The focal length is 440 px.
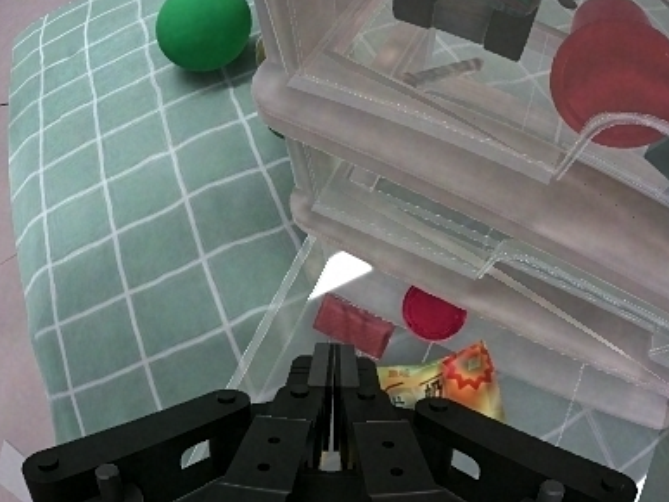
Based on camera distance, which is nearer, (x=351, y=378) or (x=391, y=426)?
(x=391, y=426)

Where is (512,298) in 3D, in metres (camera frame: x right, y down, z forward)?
(0.060, 0.016, 0.140)

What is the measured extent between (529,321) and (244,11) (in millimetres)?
237

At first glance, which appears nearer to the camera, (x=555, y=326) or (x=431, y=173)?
(x=431, y=173)

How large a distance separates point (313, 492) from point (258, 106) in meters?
0.082

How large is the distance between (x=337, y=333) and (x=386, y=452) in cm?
11.6

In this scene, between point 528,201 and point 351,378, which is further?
point 351,378

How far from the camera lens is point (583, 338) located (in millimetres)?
133

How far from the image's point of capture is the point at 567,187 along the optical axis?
8.4cm

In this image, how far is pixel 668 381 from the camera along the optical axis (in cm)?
12.4

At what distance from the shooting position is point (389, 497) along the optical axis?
60mm

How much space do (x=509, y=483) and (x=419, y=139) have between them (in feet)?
0.250

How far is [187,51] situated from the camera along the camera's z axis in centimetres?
23.8

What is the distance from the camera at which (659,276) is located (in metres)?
0.076

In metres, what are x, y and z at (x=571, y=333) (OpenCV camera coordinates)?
(0.081, 0.028, 0.134)

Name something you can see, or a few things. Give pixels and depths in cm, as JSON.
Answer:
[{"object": "green ball", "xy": [215, 14], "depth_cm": 22.8}]

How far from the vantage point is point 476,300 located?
0.460 ft

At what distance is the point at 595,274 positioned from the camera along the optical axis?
0.083m
